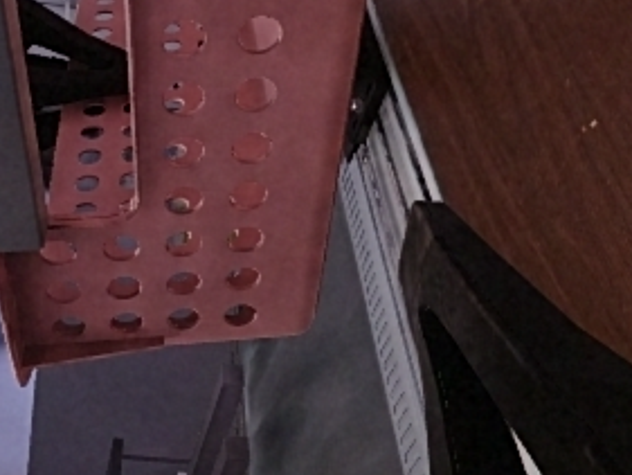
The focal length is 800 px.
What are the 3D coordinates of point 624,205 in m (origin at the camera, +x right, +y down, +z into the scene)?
(0.125, -0.015, 0.358)

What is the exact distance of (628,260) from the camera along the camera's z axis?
1.160 feet

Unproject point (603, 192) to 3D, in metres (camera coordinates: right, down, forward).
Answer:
(0.122, -0.021, 0.372)

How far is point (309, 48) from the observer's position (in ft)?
0.54

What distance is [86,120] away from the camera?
0.30 metres

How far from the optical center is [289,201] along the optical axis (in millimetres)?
195

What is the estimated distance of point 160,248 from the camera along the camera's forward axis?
0.647 feet

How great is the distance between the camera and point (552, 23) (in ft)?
1.38

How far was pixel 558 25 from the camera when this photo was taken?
415mm

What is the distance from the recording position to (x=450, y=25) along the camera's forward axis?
0.54 metres

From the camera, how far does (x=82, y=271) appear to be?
19.7cm
